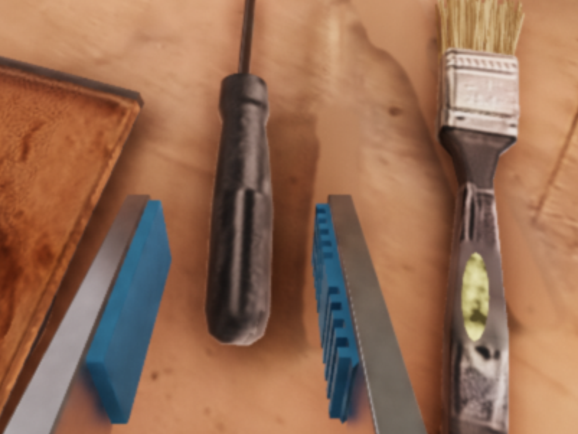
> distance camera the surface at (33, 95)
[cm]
13.8 centimetres
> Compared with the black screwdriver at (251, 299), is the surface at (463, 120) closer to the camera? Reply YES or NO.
NO
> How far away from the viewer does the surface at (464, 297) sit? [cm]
12.9 centimetres
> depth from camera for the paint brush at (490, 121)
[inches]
5.9 inches
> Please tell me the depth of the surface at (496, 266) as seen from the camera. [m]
0.133 metres
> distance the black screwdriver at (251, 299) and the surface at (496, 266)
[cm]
7.5 centimetres
